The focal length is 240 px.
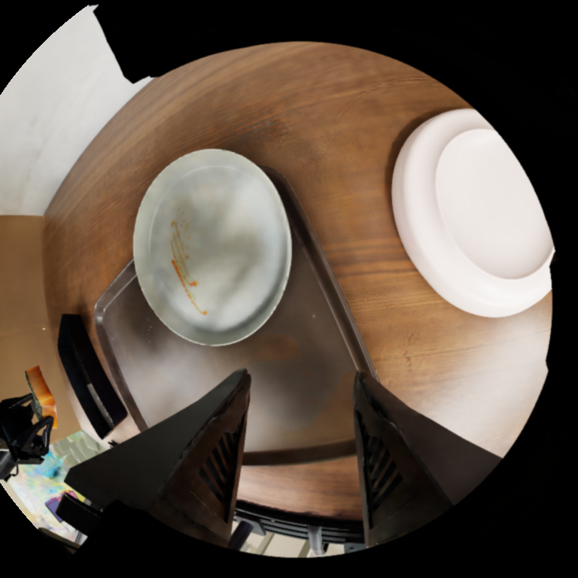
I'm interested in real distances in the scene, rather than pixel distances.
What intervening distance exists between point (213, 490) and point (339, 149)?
23.6cm

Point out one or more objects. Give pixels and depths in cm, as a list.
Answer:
- black container [107, 405]: 32.0 cm
- pale green plate [209, 252]: 22.1 cm

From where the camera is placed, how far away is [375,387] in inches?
2.81

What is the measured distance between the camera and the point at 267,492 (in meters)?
0.249

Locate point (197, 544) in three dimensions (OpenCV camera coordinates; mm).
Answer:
(-6, 16, 8)

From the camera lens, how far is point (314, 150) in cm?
19.0

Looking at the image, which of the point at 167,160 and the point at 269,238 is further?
the point at 167,160

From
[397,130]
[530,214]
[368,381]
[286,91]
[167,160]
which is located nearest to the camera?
[368,381]

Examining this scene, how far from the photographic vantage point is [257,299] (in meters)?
0.215

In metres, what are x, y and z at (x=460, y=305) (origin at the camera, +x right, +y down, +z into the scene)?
(0.133, 0.013, 0.154)

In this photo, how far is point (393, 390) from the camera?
0.607ft

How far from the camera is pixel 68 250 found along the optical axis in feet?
1.309

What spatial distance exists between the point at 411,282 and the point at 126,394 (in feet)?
1.475

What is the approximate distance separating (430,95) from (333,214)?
0.520 ft

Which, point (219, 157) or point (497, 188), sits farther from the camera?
point (219, 157)

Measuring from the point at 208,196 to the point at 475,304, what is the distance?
247mm

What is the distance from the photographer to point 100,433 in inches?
14.72

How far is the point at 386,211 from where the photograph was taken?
0.175m
